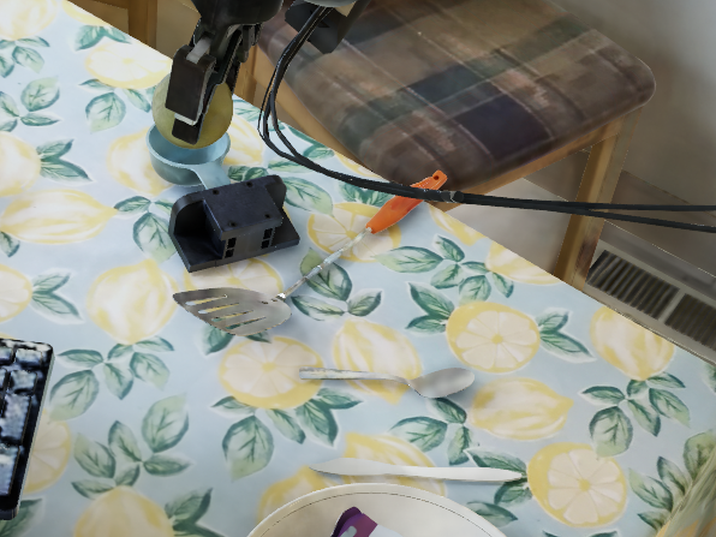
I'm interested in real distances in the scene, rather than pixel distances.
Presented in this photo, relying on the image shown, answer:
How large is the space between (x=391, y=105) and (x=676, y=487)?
887 mm

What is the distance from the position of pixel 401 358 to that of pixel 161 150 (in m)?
0.294

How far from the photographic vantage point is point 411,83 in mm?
1904

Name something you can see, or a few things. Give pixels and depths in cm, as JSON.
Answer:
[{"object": "spatula", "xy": [263, 304], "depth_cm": 114.3}, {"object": "knife", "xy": [463, 472], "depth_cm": 106.1}, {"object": "spoon", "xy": [434, 388], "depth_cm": 111.6}]

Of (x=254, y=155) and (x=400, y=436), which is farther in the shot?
(x=254, y=155)

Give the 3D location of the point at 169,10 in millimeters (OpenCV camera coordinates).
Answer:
(-350, -481, 2745)

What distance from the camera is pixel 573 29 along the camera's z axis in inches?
80.69

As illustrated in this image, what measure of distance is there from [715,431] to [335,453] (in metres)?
0.299

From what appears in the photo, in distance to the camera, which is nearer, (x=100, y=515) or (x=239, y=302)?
(x=100, y=515)

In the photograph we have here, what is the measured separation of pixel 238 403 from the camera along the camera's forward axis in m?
1.082

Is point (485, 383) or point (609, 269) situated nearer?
point (485, 383)

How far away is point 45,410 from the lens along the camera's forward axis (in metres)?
1.050

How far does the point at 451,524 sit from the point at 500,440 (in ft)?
0.364

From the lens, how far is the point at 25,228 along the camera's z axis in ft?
3.869

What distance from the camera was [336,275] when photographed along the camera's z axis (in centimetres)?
119.6

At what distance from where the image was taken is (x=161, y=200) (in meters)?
1.229

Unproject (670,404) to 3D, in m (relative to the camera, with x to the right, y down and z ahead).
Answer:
(0.244, 0.106, 1.145)

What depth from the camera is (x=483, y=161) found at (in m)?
1.823
